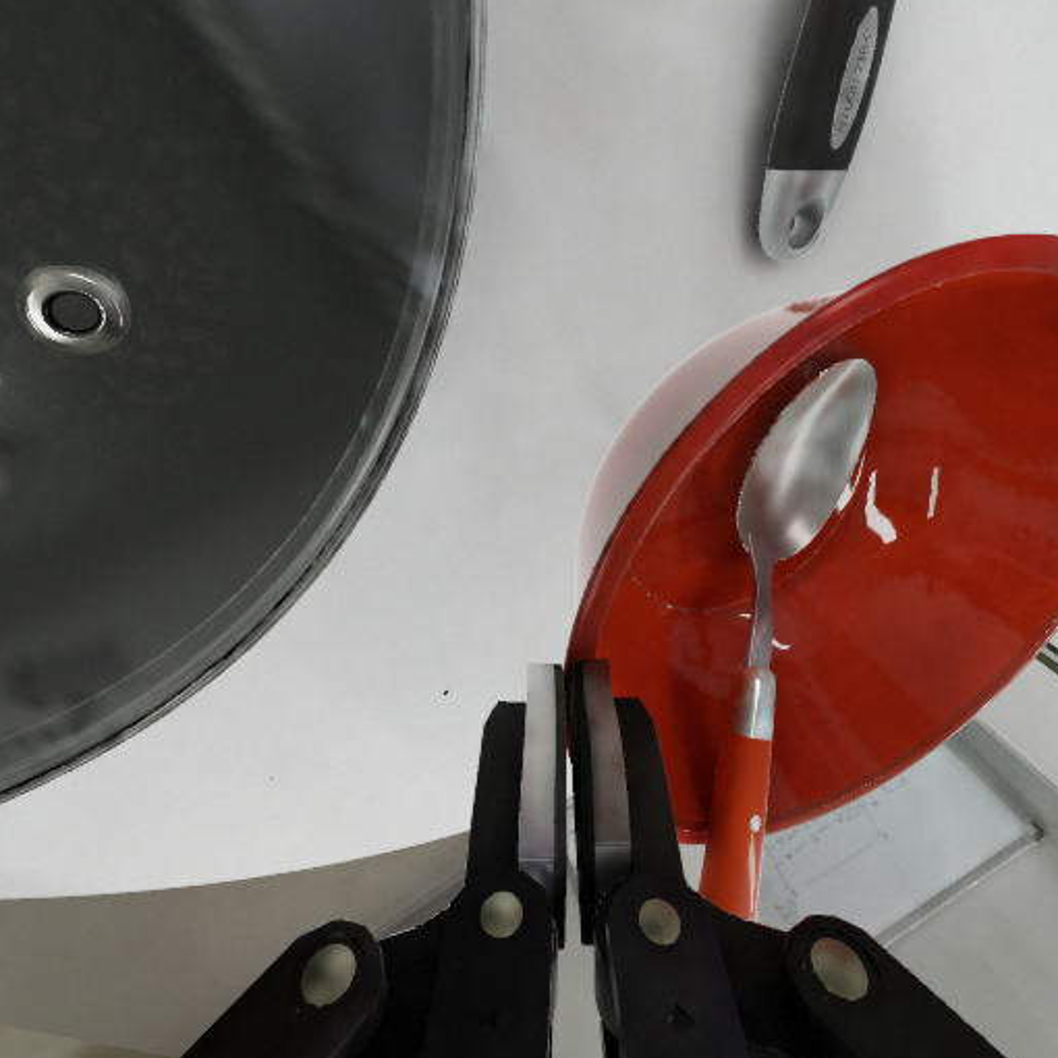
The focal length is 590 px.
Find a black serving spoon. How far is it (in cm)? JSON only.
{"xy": [793, 171], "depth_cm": 20.6}
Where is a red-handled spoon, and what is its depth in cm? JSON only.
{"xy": [785, 517], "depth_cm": 18.1}
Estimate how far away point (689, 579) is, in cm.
18.8
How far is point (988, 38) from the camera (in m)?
0.226
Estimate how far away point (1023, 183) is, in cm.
26.1
